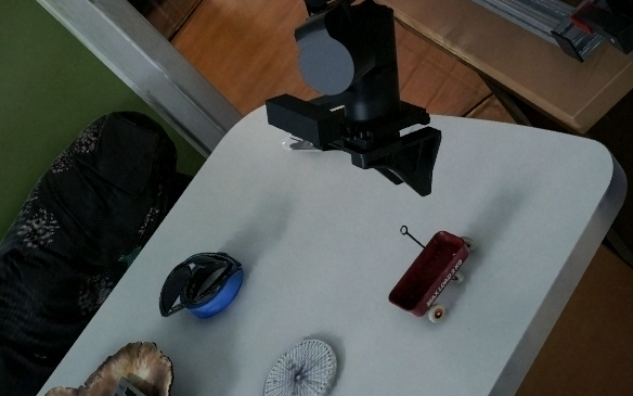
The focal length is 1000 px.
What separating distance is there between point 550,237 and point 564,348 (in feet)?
2.94

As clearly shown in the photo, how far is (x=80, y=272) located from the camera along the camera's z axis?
194.5 centimetres

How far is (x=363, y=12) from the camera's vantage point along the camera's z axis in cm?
96.1

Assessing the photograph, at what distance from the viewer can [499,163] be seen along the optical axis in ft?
3.92

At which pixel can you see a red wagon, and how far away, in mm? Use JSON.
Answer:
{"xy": [433, 269], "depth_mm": 1117}

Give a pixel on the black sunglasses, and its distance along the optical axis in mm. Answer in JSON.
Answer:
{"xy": [171, 282], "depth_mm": 1381}

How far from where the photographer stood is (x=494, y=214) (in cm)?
114.6

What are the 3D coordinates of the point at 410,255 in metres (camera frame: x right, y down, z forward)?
(0.111, 0.068, 1.191)

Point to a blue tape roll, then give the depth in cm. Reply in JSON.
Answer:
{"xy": [224, 293], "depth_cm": 134.5}

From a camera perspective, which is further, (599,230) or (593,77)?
(593,77)

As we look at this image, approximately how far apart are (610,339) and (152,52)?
3.574 feet

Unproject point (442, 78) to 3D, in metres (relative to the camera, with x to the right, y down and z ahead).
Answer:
(0.339, -0.320, 2.694)

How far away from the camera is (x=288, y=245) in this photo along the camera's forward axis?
4.442ft

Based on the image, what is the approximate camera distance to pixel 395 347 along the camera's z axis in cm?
111.3

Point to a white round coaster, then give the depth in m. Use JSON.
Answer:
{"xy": [311, 372], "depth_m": 1.159}

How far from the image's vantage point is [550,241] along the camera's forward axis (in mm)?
1069

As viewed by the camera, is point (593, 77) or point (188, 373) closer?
point (593, 77)

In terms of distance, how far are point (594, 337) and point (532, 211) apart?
0.85m

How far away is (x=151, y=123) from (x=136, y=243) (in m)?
0.24

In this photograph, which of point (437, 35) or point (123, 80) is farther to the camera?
point (123, 80)

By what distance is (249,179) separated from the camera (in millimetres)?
1520
